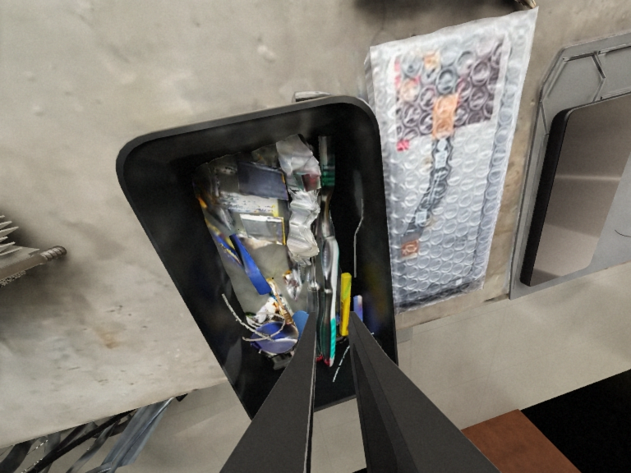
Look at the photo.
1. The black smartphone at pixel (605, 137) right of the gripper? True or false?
true
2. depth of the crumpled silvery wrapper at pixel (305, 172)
approximately 11.0 cm
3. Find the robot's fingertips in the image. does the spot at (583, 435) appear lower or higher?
lower
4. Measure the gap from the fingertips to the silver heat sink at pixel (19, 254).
approximately 17.5 cm
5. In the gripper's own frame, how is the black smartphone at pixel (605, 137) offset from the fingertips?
right 21.9 cm; up 8.9 cm; forward 9.8 cm
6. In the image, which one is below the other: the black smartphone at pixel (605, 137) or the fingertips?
the fingertips
